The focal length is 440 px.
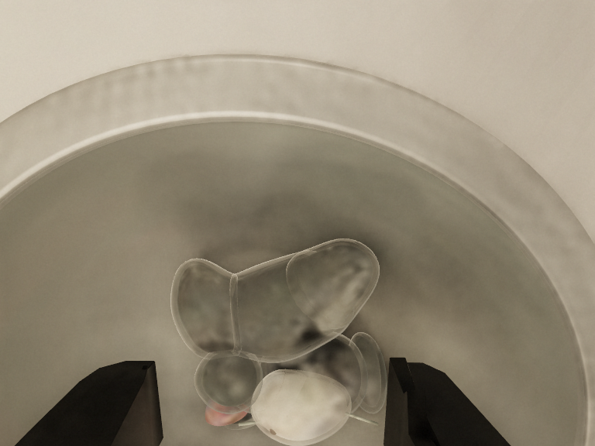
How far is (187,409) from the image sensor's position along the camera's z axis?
0.152 metres

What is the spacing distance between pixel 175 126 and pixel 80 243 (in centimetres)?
5.7

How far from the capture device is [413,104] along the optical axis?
73mm

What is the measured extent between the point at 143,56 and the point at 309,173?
51mm

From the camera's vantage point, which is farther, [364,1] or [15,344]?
[15,344]

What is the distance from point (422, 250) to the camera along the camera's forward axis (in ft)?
0.390

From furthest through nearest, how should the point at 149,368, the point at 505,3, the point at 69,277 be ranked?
the point at 69,277
the point at 149,368
the point at 505,3

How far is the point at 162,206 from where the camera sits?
12.3 cm

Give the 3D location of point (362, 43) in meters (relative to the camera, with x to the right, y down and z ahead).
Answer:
(0.011, -0.030, 0.073)

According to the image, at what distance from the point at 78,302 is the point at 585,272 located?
125 millimetres

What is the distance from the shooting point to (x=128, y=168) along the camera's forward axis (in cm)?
10.0

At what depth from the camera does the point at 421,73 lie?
74 mm

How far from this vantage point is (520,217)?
0.078 metres

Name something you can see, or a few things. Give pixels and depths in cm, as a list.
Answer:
- grey plush toy (260, 314): 11.8 cm

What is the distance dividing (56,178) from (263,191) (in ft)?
0.177

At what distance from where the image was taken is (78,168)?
0.086 metres

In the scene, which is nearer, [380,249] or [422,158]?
[422,158]

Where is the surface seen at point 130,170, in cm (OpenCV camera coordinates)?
(-3.8, -1.2, 10.2)
